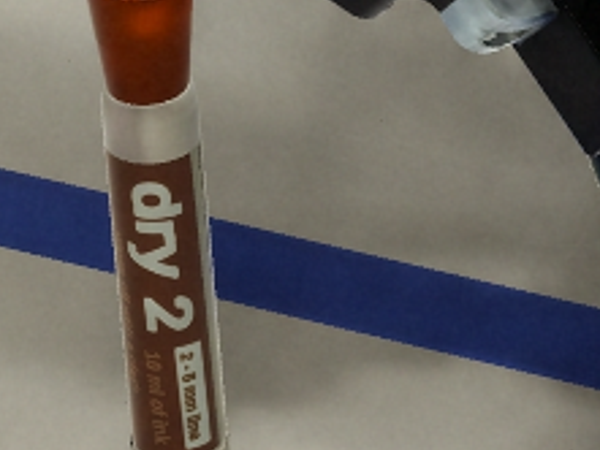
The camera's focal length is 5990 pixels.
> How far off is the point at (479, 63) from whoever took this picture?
Maybe 1201mm.
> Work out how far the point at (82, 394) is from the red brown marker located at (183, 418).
Approximately 57mm.
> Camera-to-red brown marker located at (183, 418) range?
Maybe 1063mm.
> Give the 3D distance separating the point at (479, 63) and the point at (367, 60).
About 23mm, straight-line.
